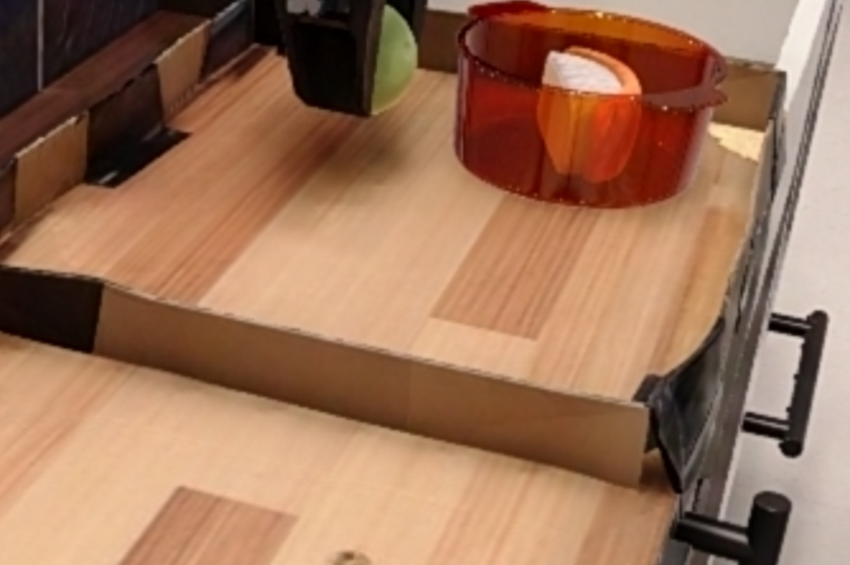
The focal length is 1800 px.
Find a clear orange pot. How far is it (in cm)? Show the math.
Location: (683, 77)
Opposite edges: (455, 90), (707, 127)
Apparent size = sqrt((707 - 455)**2 + (127 - 90)**2) = 255 px
Physical size ~ 7.8 cm
Distance = focal length * physical size / apparent size = 1800 * 7.8 / 255 = 55.1 cm
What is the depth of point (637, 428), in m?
0.406
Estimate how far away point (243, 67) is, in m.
0.653
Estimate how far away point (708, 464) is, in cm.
70.9
